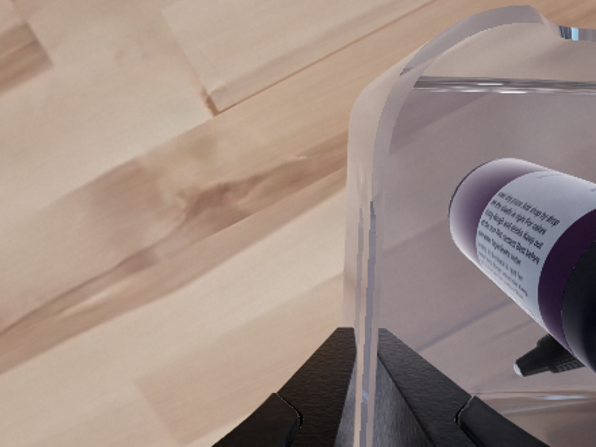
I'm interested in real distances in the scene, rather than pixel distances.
distance pixel (279,83) to pixel (329,16) = 0.03 m
distance pixel (184,430) to pixel (0,359) = 0.09 m
distance pixel (287,27) to pixel (83,312) = 0.15 m
range to pixel (287,27) = 0.20 m
depth at pixel (329,16) = 0.20 m
pixel (184,430) range from camera = 0.25 m
camera depth of pixel (0,359) = 0.24 m
